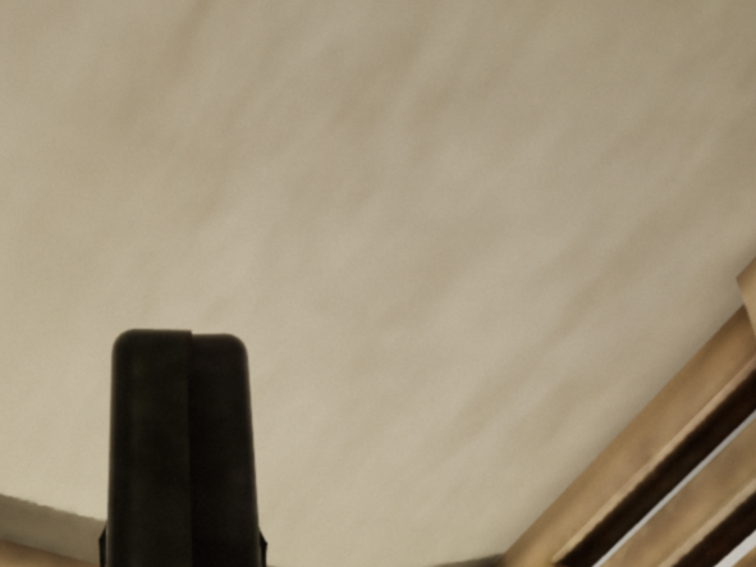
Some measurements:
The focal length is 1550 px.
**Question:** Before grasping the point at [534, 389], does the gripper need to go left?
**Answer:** no

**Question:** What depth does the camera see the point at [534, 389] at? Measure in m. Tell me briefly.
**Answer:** I'd estimate 0.287 m.

